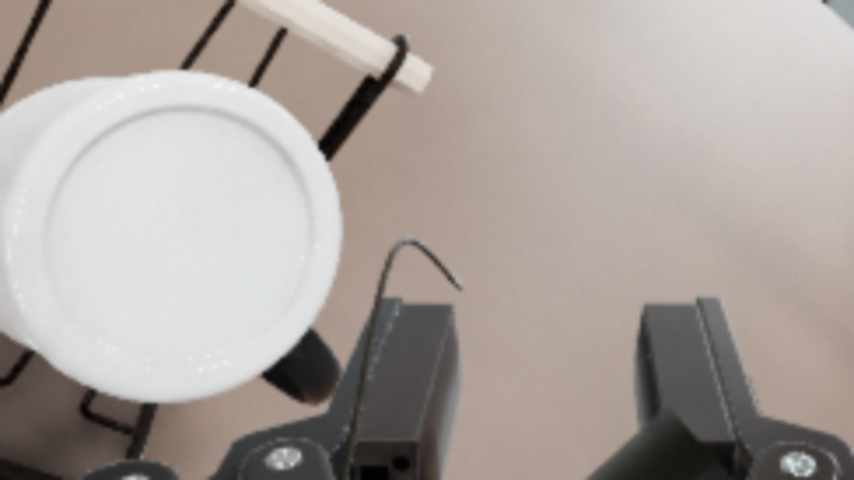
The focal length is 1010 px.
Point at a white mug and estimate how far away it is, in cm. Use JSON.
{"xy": [162, 285], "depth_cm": 26.1}
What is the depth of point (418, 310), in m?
0.189
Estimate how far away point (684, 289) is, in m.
0.733
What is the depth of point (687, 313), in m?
0.186
